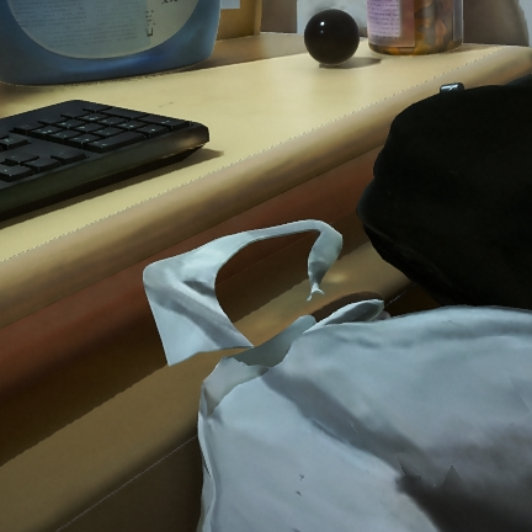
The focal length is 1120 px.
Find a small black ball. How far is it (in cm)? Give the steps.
Location: (338, 38)
Edge pixels: (331, 8), (331, 65)
Size in the image = 65 − 8 = 57 px
Real size ≈ 4.7 cm
Distance from the camera = focal length × real size ÷ size in the image = 1120 × 4.7 ÷ 57 = 92.4 cm
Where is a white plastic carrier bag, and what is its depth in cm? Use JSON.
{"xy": [381, 440], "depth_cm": 46.3}
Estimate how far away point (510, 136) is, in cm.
44.6
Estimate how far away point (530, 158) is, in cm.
43.9
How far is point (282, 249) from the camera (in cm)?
76.0
